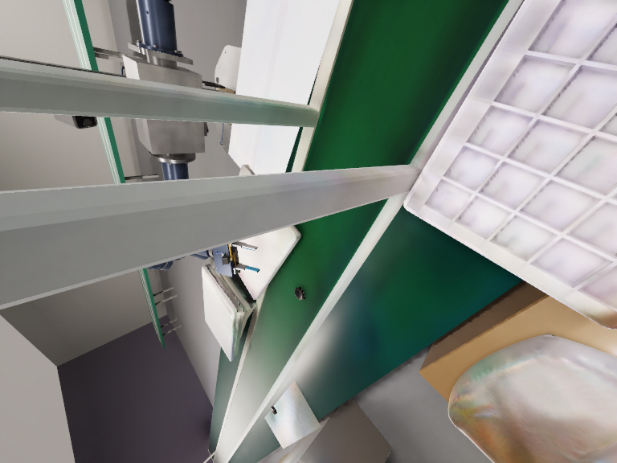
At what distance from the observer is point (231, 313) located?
3.404 ft

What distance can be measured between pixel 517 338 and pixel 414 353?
0.734 feet

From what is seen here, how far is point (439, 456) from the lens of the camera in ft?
4.513

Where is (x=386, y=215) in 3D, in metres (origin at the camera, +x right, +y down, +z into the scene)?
(0.175, -0.037, 0.491)

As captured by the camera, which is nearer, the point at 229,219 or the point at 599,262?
the point at 229,219

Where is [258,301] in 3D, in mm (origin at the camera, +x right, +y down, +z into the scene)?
(-247, 342, 1082)

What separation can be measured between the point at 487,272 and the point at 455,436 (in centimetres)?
150.0

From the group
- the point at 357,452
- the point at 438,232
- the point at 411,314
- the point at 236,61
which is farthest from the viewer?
the point at 357,452

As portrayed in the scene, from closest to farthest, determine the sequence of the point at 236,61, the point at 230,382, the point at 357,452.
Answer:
1. the point at 236,61
2. the point at 357,452
3. the point at 230,382

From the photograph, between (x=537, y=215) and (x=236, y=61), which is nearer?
(x=537, y=215)

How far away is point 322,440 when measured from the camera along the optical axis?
62.10 inches

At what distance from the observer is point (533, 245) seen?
0.323 metres

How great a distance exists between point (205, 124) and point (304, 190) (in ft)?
3.103

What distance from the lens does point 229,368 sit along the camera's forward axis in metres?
1.849

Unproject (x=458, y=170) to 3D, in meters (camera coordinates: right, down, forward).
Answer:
(0.246, -0.101, 0.360)

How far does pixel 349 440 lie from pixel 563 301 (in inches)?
76.75

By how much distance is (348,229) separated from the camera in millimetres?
585

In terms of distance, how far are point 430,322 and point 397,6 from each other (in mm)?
615

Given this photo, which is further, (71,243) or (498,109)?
(498,109)

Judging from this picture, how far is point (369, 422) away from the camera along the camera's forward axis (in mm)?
1743

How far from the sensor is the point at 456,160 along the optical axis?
0.358 metres

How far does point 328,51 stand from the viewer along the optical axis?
18.86 inches

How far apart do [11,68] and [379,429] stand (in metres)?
2.419
